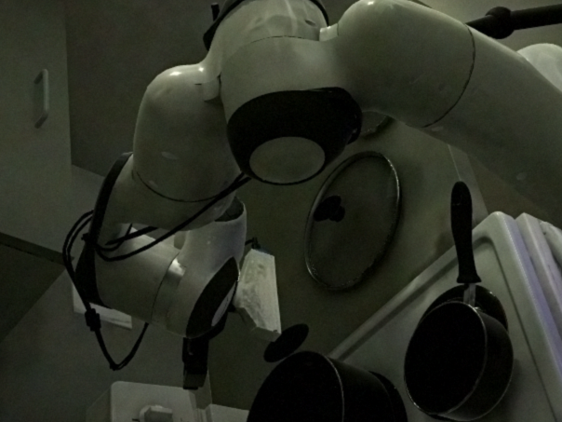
Operator: Less than 0.7 m from the camera: is that where the small black saucepan seen at <459, 358> is? Write 1 for yes and 0 for no.
Robot: 0
Operator: Along the viewing direction, how far away is the glass lid seen at <351, 205>? Round it.
Robot: About 1.9 m.
Operator: What is the direct line distance between the glass lid seen at <351, 205> and the small black saucepan seen at <459, 358>? Round it.
Robot: About 0.4 m.
Operator: So how far away from us is pixel <267, 83> in this picture? Round it.
Robot: About 1.1 m.
Operator: For the stove knob seen at <153, 415> and pixel <471, 132>, which is farther from the camera?
Robot: The stove knob seen at <153, 415>.
